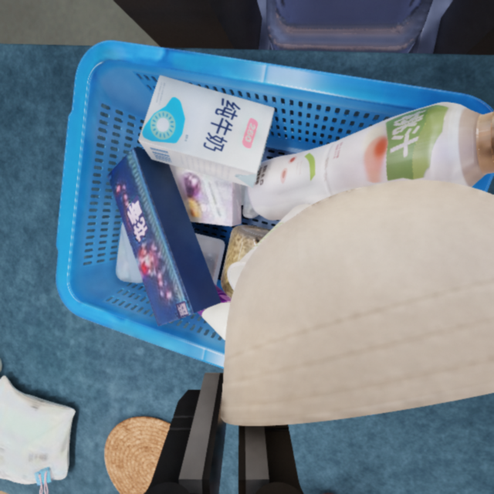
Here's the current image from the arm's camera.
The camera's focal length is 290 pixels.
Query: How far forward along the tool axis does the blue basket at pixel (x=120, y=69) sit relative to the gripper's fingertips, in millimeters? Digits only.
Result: 218
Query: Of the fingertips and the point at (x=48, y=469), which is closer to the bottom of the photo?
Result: the point at (x=48, y=469)
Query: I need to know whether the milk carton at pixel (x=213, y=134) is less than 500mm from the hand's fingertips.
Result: yes
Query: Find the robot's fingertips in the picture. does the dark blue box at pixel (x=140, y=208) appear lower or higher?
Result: higher
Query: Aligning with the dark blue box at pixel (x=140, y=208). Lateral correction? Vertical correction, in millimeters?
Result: left: 98 / up: 43
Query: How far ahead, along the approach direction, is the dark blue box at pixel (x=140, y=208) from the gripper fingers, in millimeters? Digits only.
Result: 203
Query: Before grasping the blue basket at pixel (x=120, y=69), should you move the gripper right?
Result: no
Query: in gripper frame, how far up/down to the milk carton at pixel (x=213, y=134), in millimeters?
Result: up: 108
